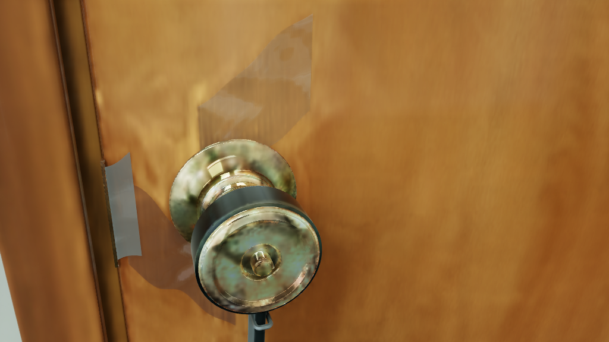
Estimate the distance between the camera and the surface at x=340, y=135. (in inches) 11.2
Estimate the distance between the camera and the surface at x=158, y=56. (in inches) 9.5
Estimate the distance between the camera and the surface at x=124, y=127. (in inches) 9.8
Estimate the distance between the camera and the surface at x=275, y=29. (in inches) 9.9
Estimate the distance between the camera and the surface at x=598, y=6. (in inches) 11.9
